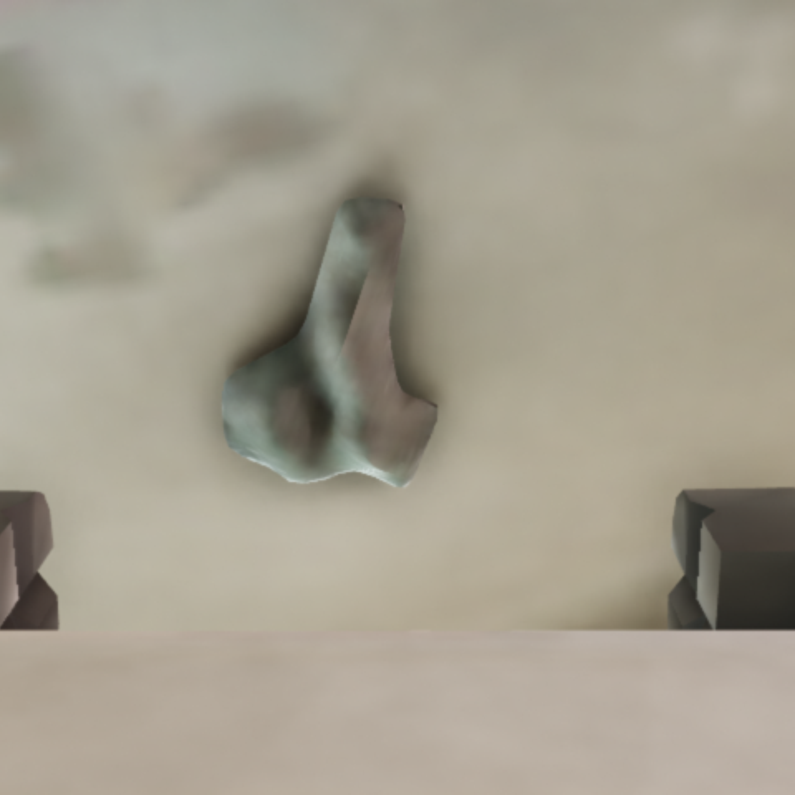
Is the pointing axis of your fingers within 2 cm of the surface at column 380, row 414?
Yes.
How much more forward travel do the fingers need to be level with the surface at column 380, row 414? I need it in centimeters.
2.0
you're the gripper. is the surface at column 448, row 600 less than 2.4 cm from your fingertips?
No.
distance from fingertips to the surface at column 759, row 481? I need it in centimeters.
5.0
